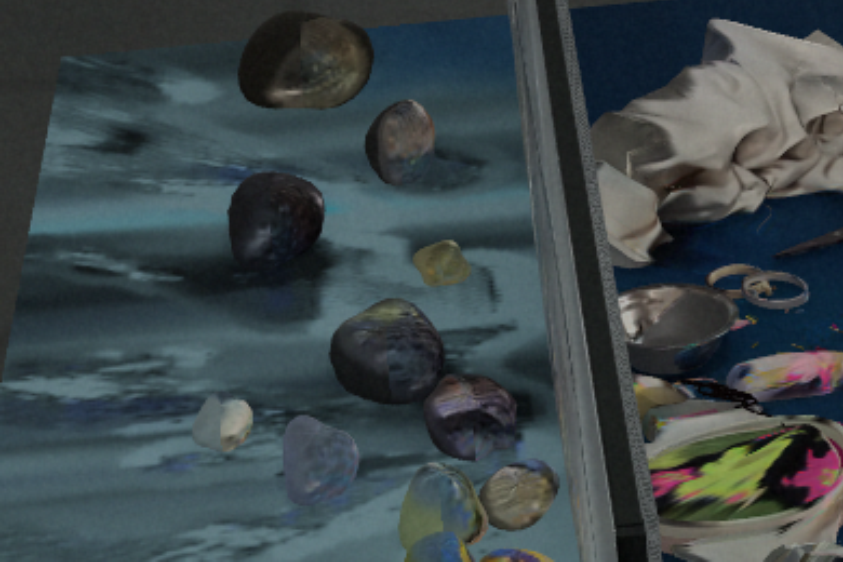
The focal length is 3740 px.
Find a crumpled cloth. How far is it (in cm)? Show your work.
Location: (748, 81)
Opposite edges: (594, 123), (840, 44)
Size in pixels = √((840 - 594)² + (123 - 44)²) = 258 px
True size ≈ 31.3 cm
Distance from the camera = focal length · true size / size in pixels = 3740 · 31.3 / 258 = 453.7 cm
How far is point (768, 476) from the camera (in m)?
3.760
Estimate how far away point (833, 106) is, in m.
4.480
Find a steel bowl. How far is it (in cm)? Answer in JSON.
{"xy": [666, 336], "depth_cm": 419.8}
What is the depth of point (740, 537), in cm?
368.4
